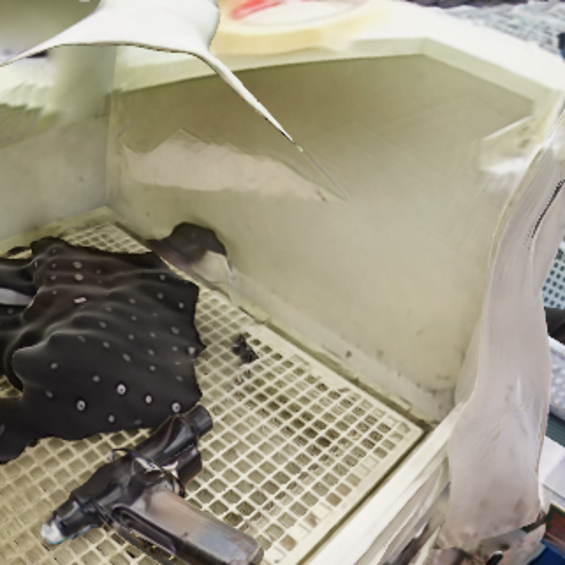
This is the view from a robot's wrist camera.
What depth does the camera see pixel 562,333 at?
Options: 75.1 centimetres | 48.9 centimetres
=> 75.1 centimetres
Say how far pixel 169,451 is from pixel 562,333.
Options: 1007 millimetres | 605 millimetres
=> 605 millimetres
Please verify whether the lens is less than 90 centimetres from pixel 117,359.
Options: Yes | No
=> Yes
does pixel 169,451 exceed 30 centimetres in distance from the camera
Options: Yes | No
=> Yes
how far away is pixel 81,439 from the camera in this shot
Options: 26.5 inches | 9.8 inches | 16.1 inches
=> 16.1 inches
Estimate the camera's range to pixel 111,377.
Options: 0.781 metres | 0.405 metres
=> 0.405 metres
